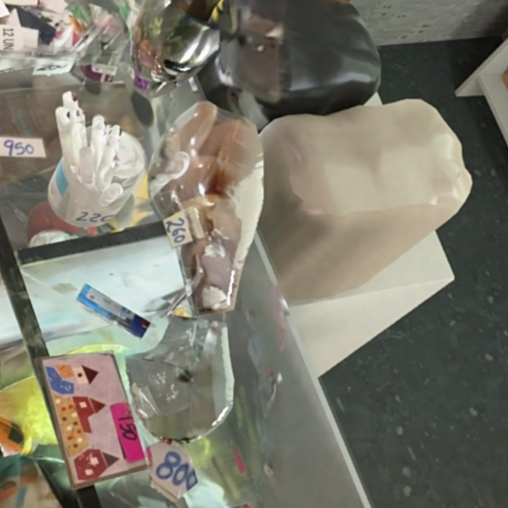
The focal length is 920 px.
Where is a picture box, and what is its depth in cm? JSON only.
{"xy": [99, 438], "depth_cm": 85.9}
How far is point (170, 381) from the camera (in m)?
0.900
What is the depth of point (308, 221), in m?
1.131
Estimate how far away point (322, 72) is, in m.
1.207
